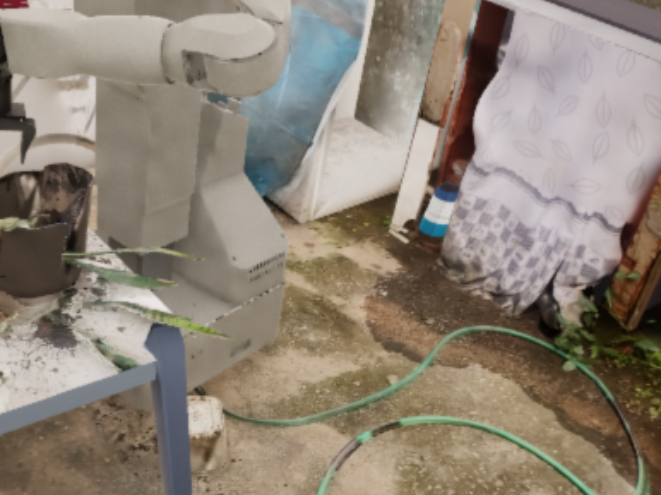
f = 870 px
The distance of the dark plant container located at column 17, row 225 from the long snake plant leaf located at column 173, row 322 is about 0.30 metres.
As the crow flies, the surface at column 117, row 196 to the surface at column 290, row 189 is 1.02 metres.
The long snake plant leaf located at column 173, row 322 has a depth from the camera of 1.47 metres.
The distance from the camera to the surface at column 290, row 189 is 2.96 metres.
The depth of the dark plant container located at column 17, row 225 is 1.35 metres.
